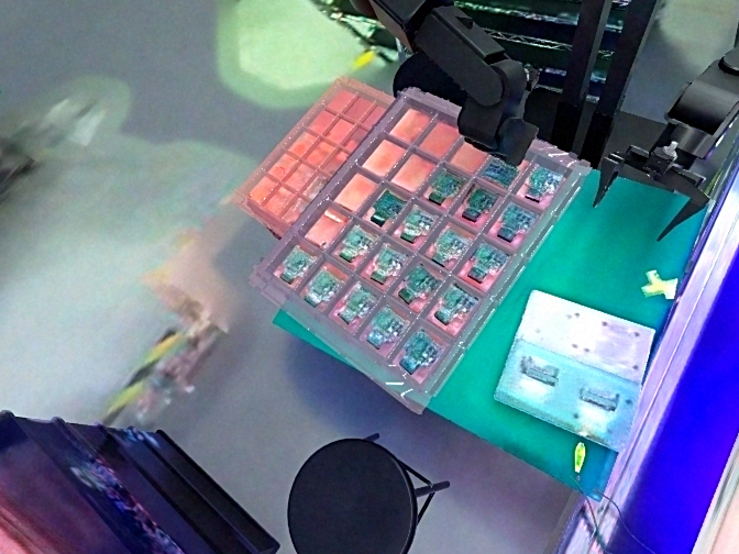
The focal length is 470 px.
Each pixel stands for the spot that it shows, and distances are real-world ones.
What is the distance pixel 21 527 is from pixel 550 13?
6.965 feet

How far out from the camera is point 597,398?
2.338ft

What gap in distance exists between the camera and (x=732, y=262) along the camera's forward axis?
2.526 ft

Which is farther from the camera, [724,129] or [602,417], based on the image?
[602,417]

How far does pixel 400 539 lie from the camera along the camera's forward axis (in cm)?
102.4

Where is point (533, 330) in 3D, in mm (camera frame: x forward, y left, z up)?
(780, -274, -87)

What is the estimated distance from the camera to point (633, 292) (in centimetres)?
77.8

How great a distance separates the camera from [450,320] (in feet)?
2.537

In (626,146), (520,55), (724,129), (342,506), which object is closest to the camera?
(724,129)

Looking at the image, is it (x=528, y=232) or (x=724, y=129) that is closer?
(x=724, y=129)

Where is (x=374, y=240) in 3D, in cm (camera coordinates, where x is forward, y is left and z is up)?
(85.9, -1.0, 6.9)

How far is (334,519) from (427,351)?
0.551m

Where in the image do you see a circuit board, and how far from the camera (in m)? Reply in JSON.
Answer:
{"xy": [426, 354], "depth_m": 0.761}

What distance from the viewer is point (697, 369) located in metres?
0.724

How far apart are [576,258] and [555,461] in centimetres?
33.7

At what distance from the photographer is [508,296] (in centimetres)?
82.0

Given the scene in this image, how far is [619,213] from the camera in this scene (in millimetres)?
832

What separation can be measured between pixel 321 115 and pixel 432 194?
68.9 centimetres
